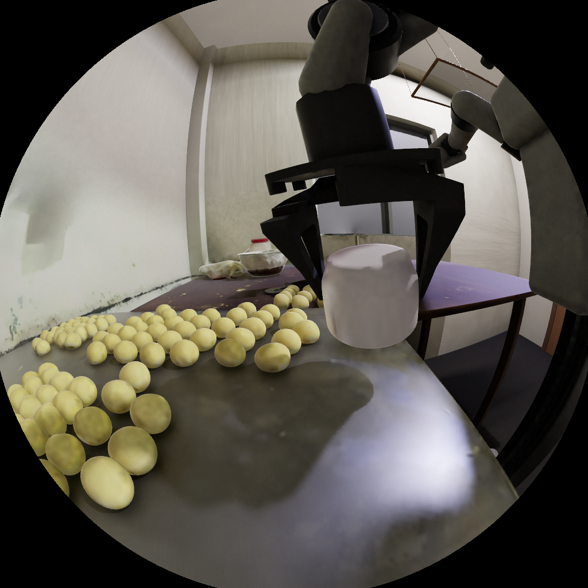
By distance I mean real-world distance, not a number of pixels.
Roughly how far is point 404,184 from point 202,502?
19.3cm

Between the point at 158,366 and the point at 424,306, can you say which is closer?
the point at 158,366

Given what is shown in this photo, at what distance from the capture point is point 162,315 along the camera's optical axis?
318 millimetres

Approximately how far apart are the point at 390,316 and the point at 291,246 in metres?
0.078

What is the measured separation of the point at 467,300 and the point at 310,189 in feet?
1.453

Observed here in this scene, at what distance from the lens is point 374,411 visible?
0.412ft

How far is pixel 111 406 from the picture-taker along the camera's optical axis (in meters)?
0.102

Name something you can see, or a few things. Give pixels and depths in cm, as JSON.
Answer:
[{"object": "white container", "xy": [386, 288], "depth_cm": 11.8}, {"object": "dough ball", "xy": [205, 341], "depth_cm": 22.6}]

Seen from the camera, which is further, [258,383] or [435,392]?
[258,383]

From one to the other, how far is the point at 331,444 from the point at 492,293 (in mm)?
601

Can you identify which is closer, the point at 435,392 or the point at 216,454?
the point at 216,454

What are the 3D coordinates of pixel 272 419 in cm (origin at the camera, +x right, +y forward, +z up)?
(-1.5, 12.8, -8.8)

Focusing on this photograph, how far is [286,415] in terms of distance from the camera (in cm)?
13.1

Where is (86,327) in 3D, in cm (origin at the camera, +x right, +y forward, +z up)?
(-38.6, 24.9, -6.1)

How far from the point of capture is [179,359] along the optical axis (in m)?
0.187

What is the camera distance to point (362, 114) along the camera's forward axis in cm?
7.8

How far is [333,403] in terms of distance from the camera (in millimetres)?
140

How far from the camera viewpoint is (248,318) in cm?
26.4
